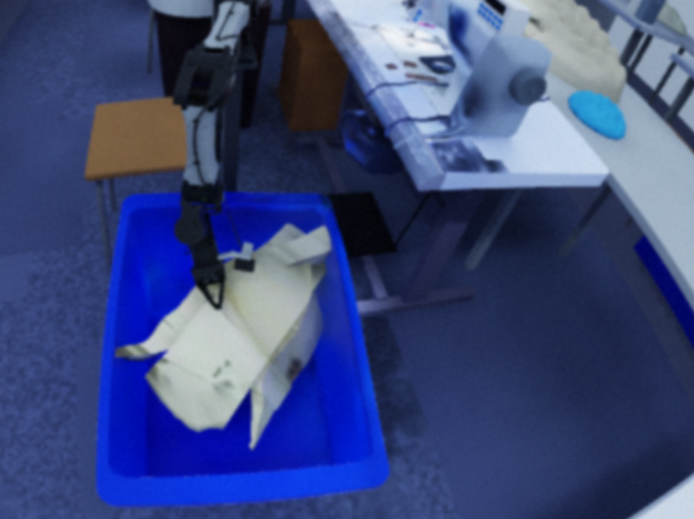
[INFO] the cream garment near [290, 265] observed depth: 1147 millimetres
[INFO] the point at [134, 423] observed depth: 981 millimetres
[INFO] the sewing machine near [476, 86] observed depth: 880 millimetres
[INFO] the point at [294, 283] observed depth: 1112 millimetres
